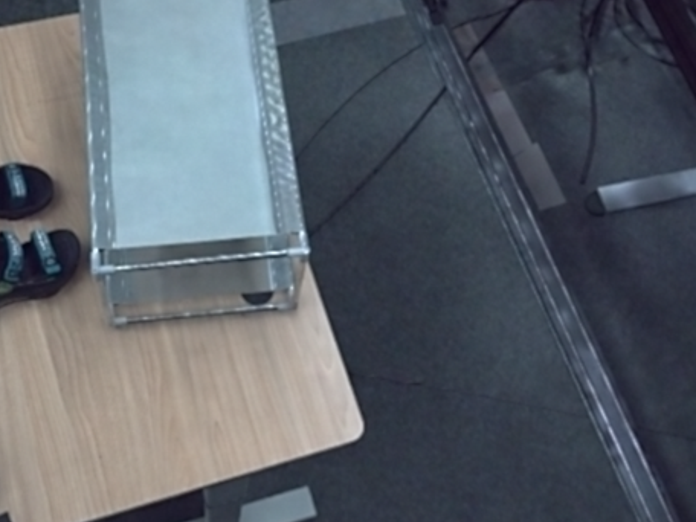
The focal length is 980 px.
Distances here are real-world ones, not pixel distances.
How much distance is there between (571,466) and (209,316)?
0.980 meters

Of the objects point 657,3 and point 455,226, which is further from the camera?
point 455,226

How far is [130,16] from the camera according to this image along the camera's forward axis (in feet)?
4.468

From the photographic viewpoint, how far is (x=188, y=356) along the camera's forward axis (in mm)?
1361

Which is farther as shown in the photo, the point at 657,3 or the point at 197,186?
the point at 657,3

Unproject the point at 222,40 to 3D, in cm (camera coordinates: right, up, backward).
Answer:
(-17.8, 31.1, -136.4)

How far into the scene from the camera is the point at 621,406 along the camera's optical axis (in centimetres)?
208.2

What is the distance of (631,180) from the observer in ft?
7.669

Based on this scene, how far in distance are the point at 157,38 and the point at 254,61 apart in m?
0.138

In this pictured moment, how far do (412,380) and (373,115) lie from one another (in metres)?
0.654

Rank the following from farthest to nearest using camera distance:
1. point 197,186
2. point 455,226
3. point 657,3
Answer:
1. point 455,226
2. point 657,3
3. point 197,186

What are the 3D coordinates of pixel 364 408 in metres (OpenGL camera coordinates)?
(0.032, -0.302, -2.022)

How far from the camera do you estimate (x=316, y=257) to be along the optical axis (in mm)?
2146

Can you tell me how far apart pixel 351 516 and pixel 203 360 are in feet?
2.314

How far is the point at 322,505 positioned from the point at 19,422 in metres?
0.791

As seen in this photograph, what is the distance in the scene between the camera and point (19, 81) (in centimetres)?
150.9

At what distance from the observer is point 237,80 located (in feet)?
4.395

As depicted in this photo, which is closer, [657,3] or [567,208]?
[657,3]

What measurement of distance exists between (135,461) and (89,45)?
0.567 m

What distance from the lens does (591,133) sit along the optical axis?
7.766 ft

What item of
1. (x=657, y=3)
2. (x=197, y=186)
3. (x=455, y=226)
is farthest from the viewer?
(x=455, y=226)

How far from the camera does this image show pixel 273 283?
1.415m

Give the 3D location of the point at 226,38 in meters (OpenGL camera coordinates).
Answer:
(-0.172, 0.313, -1.366)
